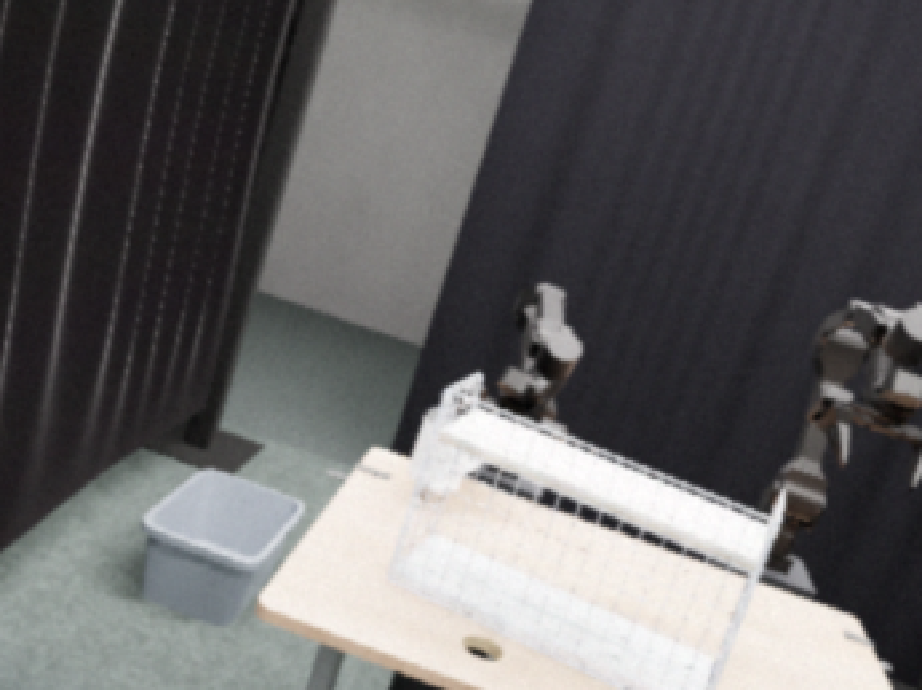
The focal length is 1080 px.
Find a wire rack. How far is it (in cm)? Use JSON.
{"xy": [554, 466], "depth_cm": 128.2}
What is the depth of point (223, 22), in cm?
257.4
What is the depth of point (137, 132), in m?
2.20
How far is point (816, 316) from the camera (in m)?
3.02
